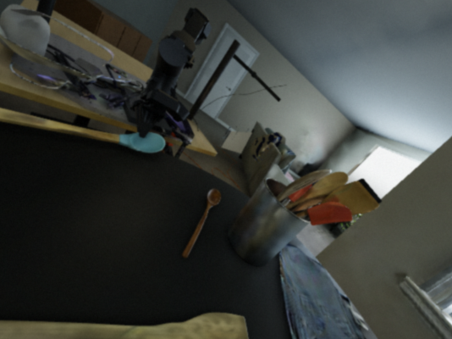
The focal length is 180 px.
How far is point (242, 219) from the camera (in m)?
0.40
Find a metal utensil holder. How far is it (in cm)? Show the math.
Pixel: (248, 233)
Edge pixels: (246, 204), (285, 245)
Span in the image = √((285 - 246)² + (245 - 204)²) = 57 px
Real span ≈ 12.2 cm
Distance from the camera = focal length · real span / span in the image = 180 · 12.2 / 57 = 38.5 cm
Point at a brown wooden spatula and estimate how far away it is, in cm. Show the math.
Pixel: (357, 203)
Edge pixels: (336, 189), (358, 214)
Span in the image = √((358 - 336)² + (214 - 189)²) = 33 px
Real span ≈ 7.3 cm
Distance from the camera = focal length · real span / span in the image = 180 · 7.3 / 33 = 39.8 cm
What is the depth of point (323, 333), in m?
0.37
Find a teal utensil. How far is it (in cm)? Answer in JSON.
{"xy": [146, 145], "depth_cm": 44.8}
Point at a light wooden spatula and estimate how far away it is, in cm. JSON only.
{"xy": [9, 338], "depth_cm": 14.7}
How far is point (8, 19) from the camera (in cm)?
44.2
